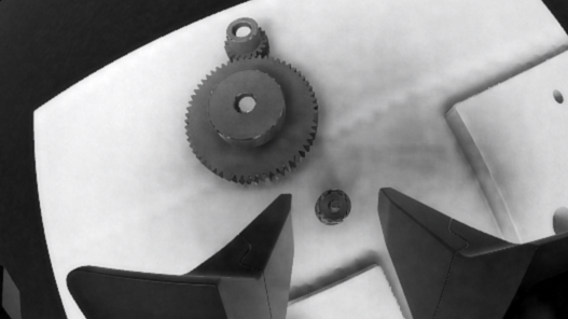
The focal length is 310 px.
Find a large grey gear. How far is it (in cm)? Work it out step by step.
Pixel: (216, 147)
Edge pixels: (184, 120), (317, 120)
Size in pixels = 317 - 184 = 133 px
Physical size ≈ 6.2 cm
Depth = focal length × physical size / size in pixels = 310 × 6.2 / 133 = 14.5 cm
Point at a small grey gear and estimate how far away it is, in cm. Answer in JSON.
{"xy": [248, 42], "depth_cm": 13.9}
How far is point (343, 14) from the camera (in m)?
0.166
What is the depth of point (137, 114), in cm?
14.9
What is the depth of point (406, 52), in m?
0.158
